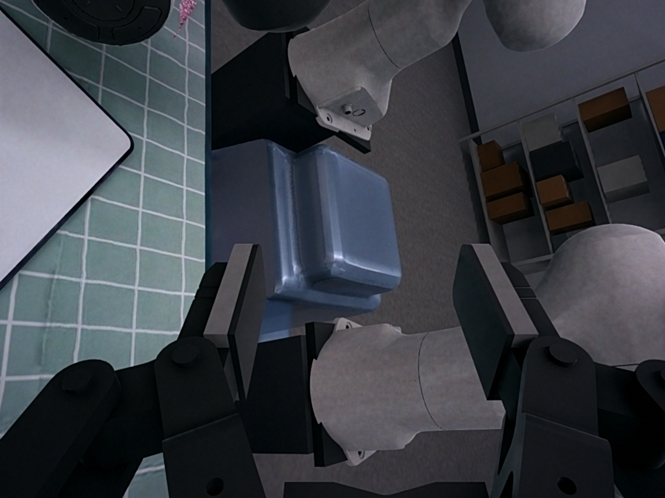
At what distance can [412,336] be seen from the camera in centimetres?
52.5

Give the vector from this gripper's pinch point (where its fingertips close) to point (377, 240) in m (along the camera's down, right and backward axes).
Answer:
(-0.021, 0.066, -0.598)

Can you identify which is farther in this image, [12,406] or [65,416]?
[12,406]

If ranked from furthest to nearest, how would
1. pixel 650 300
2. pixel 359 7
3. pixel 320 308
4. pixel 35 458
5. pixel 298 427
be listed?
pixel 320 308 → pixel 359 7 → pixel 298 427 → pixel 650 300 → pixel 35 458

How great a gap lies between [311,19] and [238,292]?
28.7 cm

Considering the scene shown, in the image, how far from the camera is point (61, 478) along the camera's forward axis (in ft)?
0.232

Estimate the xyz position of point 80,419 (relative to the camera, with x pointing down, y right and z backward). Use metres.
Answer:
(0.029, -0.043, -0.076)

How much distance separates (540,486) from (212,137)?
78.7 cm

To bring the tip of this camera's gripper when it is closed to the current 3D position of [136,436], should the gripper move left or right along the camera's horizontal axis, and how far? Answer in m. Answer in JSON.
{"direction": "left", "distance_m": 0.046}

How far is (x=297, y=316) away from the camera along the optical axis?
78.9cm

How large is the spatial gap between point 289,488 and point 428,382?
0.428 meters

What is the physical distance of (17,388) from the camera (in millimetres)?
316

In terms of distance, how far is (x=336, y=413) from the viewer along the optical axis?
52.7 centimetres

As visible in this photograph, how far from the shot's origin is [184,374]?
84 mm

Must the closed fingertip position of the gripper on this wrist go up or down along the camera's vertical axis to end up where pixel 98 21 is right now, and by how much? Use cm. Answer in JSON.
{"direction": "up", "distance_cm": 13.3}

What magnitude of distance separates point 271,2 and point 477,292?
0.898 feet

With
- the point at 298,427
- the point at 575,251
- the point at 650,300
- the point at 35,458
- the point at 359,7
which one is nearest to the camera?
the point at 35,458

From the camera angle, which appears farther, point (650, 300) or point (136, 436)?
point (650, 300)

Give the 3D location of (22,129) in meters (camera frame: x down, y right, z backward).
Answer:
(-0.096, -0.249, -0.358)

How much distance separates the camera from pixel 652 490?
85 mm

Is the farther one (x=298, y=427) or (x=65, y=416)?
(x=298, y=427)

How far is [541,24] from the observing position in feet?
1.670

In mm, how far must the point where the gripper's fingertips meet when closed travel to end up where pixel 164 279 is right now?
347

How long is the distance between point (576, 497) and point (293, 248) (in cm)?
61.2

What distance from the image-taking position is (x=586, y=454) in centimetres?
6.5

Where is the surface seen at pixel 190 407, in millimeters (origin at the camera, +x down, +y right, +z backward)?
(28, -25, -78)

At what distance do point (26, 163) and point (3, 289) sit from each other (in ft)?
0.334
